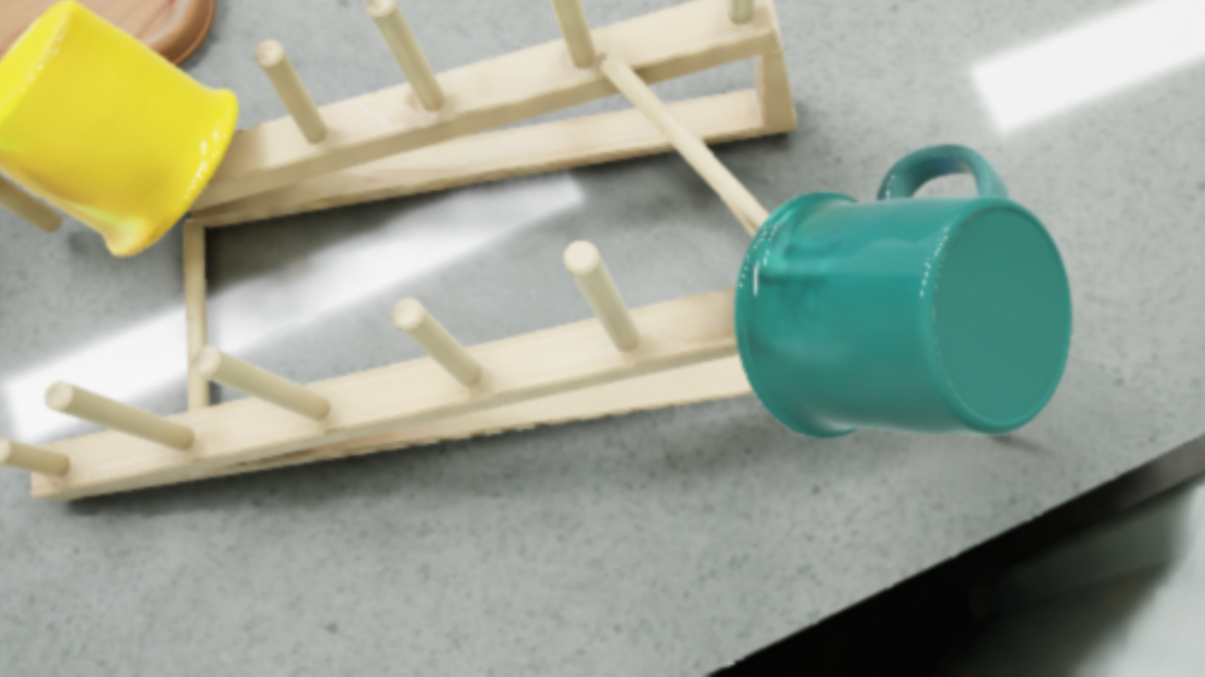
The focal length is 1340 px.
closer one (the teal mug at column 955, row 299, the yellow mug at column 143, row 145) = teal mug
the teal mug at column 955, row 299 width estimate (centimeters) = 10
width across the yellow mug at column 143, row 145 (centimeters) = 9
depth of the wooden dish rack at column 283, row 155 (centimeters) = 52
